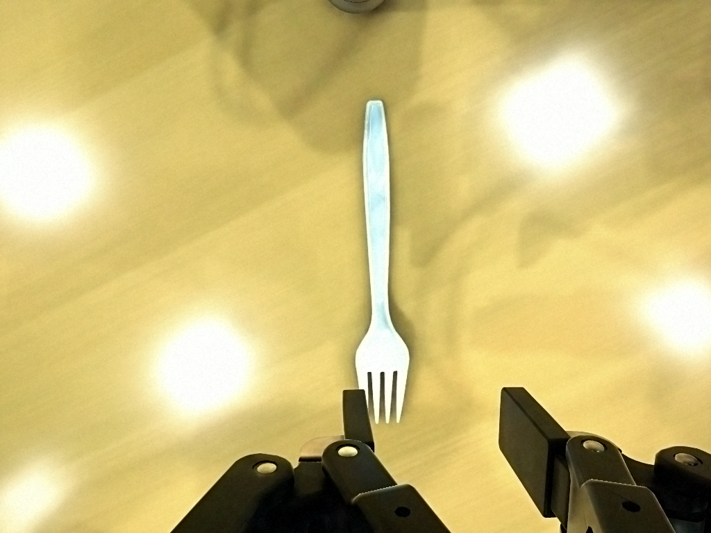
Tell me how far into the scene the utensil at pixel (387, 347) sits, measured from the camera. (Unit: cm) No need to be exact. 24 centimetres
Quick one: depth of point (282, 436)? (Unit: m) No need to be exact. 0.27 metres
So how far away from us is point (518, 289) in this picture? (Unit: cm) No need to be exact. 26 centimetres
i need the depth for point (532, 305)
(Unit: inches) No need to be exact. 10 inches
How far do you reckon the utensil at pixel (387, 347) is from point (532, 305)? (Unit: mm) 77 millimetres
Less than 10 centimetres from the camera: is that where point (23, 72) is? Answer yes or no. No
